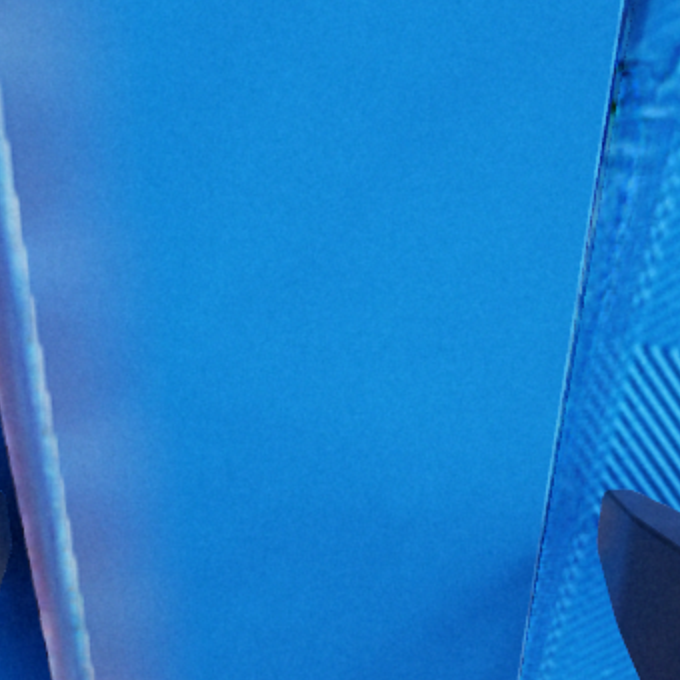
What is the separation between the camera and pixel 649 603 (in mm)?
143

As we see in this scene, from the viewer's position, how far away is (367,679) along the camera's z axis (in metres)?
0.17

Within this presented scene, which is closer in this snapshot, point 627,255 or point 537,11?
point 537,11

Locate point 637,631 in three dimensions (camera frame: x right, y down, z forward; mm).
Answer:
(39, 38, 148)

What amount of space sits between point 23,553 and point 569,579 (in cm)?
9.2

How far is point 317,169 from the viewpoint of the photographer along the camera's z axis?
0.13 metres

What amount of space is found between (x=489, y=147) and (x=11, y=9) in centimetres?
5.6

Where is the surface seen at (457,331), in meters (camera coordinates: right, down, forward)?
(0.015, -0.001, 0.142)

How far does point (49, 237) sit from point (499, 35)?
58 millimetres

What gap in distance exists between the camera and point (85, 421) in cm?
14.6

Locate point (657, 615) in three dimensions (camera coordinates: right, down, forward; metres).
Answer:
(0.040, 0.034, 0.141)

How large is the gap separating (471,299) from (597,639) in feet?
0.28

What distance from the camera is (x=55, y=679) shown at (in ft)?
0.55

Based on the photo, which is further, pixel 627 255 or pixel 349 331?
pixel 627 255

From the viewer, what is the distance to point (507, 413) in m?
0.15

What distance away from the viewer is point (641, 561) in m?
0.14

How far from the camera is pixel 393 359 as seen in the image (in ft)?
0.47

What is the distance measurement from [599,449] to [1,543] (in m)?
0.09

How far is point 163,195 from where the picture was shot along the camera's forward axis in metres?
0.13
